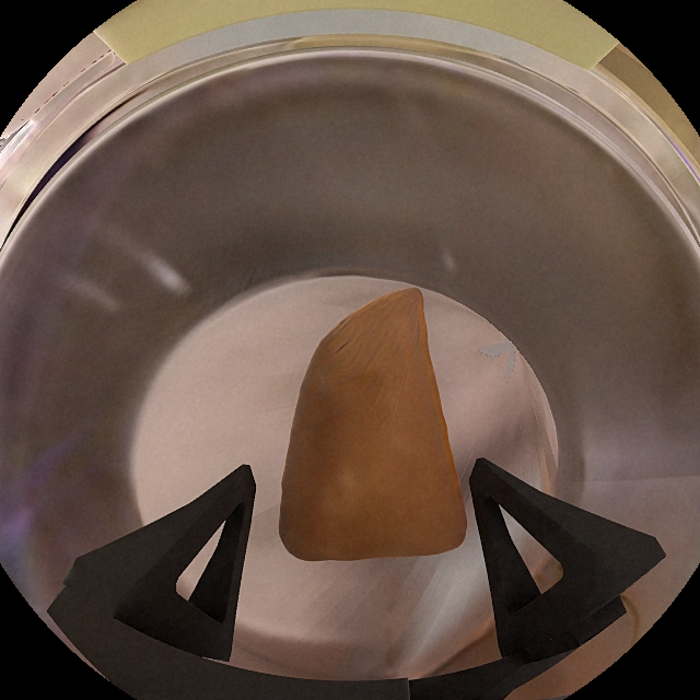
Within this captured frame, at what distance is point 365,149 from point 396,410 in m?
0.095

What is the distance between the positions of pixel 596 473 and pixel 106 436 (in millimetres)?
235

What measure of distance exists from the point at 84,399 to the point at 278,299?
0.344 ft

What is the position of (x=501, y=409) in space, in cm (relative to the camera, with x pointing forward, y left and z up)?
(11.3, -6.8, -2.7)

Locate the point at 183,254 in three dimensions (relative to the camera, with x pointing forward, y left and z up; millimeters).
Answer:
(99, 70, 40)

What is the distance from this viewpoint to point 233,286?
12.0 centimetres

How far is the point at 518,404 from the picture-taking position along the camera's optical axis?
113 mm

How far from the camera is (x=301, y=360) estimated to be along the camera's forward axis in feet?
0.389

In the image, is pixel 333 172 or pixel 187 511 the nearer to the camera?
pixel 187 511

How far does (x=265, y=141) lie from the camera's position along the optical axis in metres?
0.079

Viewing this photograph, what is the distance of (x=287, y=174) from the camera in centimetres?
9.2

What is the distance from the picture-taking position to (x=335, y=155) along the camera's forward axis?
88 millimetres

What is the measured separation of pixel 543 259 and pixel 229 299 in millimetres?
140

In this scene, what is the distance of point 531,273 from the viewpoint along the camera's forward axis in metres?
0.100

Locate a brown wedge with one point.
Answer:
(386, 394)

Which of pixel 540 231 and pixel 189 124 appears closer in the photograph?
pixel 189 124

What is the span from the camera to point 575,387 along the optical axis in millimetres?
102

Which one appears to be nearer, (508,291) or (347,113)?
(347,113)
